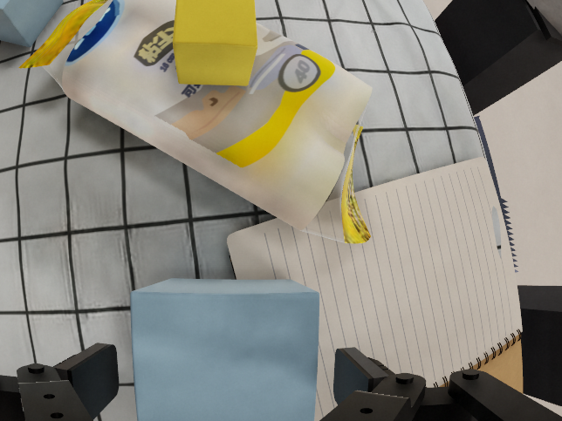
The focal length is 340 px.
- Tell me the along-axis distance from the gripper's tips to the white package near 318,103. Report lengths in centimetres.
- About 2.5 cm
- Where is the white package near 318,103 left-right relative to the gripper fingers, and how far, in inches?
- Right 1.8 in
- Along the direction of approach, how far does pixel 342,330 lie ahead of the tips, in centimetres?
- About 6.2 cm
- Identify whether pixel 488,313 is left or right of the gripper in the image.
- Right
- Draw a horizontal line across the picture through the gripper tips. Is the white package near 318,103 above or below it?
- Above
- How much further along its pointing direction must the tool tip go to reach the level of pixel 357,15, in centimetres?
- About 7.6 cm
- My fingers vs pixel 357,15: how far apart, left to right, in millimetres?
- Right 98 mm
